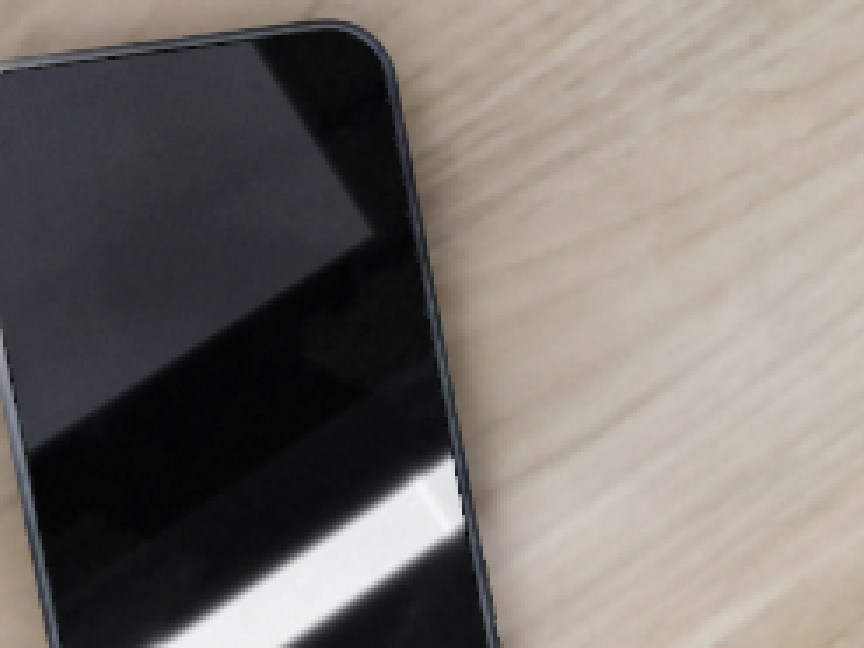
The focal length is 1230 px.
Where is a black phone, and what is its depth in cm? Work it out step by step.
Position in the image: (211, 600)
Edge pixels: (25, 526), (464, 446)
Size in the image = sqrt((464 - 25)**2 + (526 - 446)**2) = 446 px
Actual size ~ 7.8 cm
Distance = focal length * actual size / size in the image = 1230 * 7.8 / 446 = 21.5 cm
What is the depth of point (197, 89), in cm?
22.0
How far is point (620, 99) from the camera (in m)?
0.252
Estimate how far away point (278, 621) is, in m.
0.222
